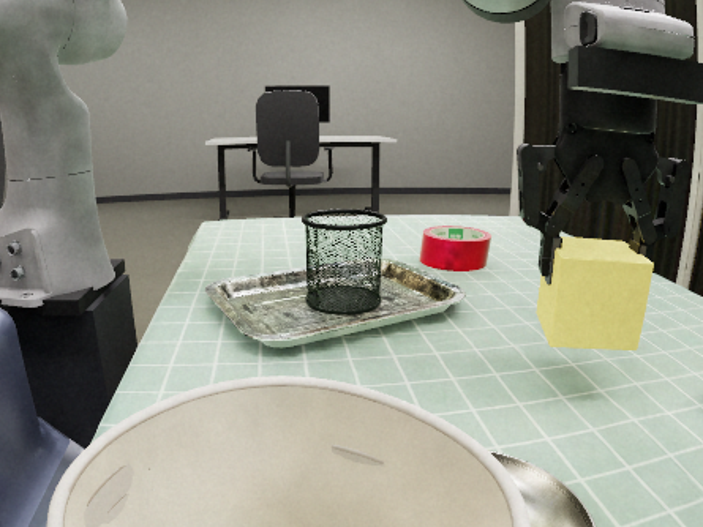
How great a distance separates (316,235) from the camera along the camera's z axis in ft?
1.714

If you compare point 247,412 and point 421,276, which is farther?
point 421,276

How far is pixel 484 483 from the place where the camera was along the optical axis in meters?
0.080

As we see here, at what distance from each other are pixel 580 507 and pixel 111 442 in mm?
253

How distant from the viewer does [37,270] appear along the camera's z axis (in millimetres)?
519

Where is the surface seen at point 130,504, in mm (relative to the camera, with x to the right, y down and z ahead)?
(-41, 46, 84)

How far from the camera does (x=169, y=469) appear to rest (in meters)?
0.093

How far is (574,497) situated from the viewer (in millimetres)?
249

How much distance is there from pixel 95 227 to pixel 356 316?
0.333m

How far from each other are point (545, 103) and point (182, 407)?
4.618ft

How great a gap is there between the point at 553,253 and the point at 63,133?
1.684ft

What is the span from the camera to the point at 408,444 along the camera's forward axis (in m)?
0.095

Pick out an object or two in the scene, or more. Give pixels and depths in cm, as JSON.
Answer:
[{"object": "yellow cube", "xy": [604, 284], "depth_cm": 34.5}, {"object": "black mesh pen holder", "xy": [368, 305], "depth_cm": 55.5}, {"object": "red tape roll", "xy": [462, 250], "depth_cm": 69.0}, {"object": "silver tray", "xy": [269, 295], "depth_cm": 59.0}]

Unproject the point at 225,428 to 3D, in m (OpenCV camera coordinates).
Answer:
(-0.026, 0.034, 0.100)

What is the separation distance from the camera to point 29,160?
49.6 centimetres

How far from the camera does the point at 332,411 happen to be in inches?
4.08

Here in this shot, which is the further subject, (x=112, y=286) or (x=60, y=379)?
(x=112, y=286)

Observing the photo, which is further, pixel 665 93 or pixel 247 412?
pixel 665 93
